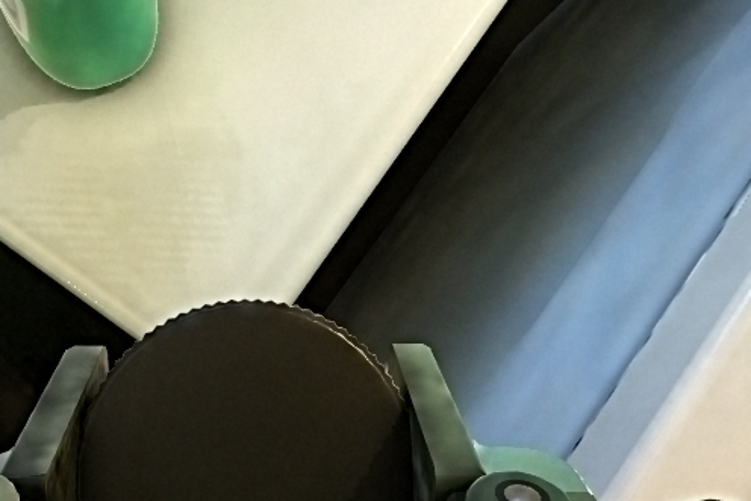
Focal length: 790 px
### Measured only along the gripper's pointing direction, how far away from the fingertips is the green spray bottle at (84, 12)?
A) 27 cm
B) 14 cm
B) 14 cm

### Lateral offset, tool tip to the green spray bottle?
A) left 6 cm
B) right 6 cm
A) left 6 cm

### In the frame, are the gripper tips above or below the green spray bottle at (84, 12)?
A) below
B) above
A) below

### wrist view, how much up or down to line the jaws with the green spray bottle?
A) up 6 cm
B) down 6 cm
A) up 6 cm

